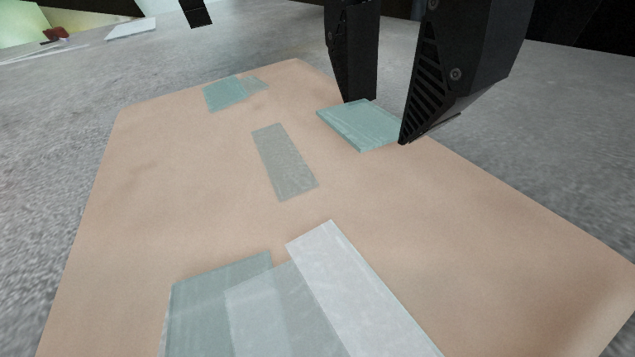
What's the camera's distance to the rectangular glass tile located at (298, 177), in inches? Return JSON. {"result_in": 5.6}
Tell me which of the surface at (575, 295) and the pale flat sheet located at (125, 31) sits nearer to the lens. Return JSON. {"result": "surface at (575, 295)"}
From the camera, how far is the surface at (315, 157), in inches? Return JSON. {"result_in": 6.2}
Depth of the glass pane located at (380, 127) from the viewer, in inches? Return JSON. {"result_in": 5.4}
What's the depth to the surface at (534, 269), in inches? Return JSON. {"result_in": 3.6}
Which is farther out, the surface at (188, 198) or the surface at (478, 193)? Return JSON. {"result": "surface at (188, 198)"}
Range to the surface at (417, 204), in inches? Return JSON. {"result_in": 4.7}
